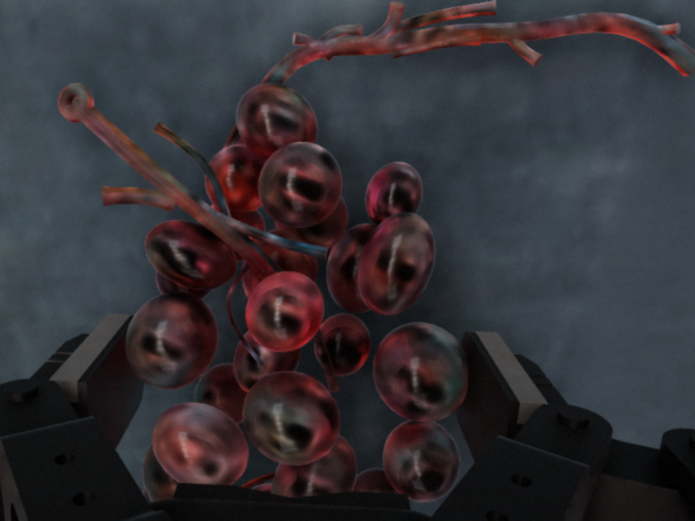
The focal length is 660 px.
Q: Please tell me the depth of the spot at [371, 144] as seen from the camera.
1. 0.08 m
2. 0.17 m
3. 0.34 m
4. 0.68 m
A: 2. 0.17 m
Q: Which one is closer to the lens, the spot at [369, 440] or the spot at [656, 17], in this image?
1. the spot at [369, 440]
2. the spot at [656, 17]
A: 2. the spot at [656, 17]
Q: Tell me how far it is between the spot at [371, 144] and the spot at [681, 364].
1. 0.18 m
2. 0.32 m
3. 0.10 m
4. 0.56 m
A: 3. 0.10 m
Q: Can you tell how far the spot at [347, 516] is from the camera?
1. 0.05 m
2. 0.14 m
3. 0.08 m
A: 3. 0.08 m
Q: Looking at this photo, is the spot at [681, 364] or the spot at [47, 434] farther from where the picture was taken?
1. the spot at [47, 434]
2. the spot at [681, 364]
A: 2. the spot at [681, 364]
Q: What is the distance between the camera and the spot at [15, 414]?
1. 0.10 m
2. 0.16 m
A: 1. 0.10 m
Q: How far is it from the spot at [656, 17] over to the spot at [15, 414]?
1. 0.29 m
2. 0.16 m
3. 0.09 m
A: 2. 0.16 m
